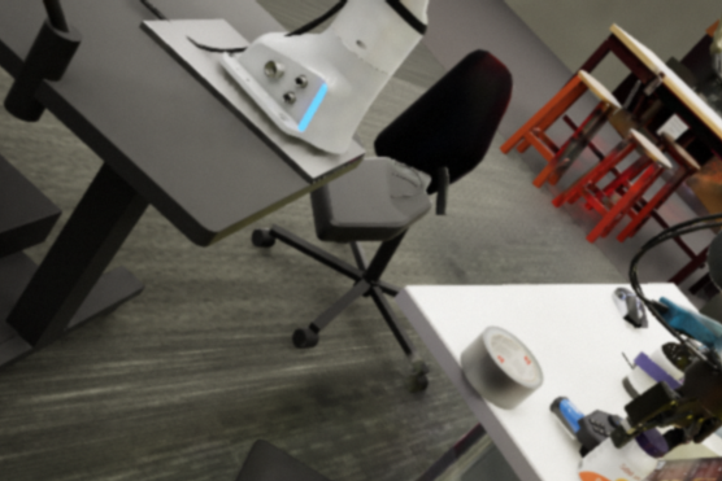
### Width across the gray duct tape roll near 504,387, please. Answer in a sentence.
From the image, the width of the gray duct tape roll near 504,387 is estimated at 10.2 cm.

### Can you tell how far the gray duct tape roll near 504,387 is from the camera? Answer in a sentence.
The distance between the camera and the gray duct tape roll near 504,387 comes out to 96.5 cm.

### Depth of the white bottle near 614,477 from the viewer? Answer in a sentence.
The white bottle near 614,477 lies at roughly 95.7 cm from the camera.

